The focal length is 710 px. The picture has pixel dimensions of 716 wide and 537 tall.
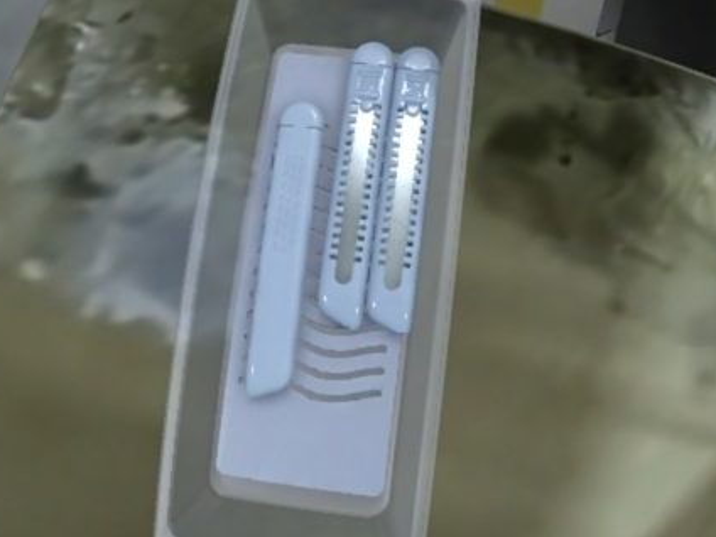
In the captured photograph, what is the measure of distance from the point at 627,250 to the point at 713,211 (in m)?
0.060

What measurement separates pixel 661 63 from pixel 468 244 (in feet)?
0.537

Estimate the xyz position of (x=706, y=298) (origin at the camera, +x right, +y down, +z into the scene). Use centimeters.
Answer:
(19.4, 1.8, 36.3)

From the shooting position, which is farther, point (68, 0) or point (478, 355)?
point (68, 0)

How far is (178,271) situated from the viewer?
381mm

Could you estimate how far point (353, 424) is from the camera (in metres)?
0.357

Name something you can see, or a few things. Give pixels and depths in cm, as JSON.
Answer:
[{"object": "white slotted plate", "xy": [260, 429], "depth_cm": 35.9}, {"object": "clear plastic box", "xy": [308, 10], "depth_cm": 36.0}]

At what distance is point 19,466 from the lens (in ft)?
1.209

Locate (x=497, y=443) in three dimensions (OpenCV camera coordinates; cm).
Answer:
(7.2, 9.2, 35.8)

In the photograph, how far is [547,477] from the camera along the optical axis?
354mm

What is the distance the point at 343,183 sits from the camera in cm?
37.0

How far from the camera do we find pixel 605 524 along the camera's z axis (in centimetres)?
34.8

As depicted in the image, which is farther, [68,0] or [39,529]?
[68,0]

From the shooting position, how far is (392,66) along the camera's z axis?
375mm

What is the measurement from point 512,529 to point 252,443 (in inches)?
5.62

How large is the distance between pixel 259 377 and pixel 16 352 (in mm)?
151

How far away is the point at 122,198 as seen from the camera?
38.9 centimetres
